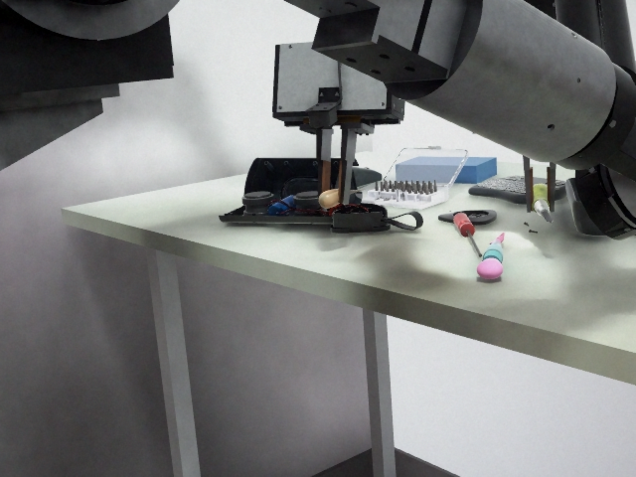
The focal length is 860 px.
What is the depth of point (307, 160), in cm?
123.0
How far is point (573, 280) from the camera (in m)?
0.797
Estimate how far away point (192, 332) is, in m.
1.584
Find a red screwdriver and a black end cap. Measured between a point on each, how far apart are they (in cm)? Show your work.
Red screwdriver: at (461, 219), depth ≈ 101.6 cm
Black end cap: at (376, 223), depth ≈ 105.2 cm
Offset across the image ≈ 9.9 cm
Depth offset = 105.2 - 101.6 = 3.6 cm
Total distance = √(offset across the image² + depth offset²) = √(9.9² + 3.6²) = 10.5 cm
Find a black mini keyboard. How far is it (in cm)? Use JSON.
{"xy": [516, 183], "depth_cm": 120.5}
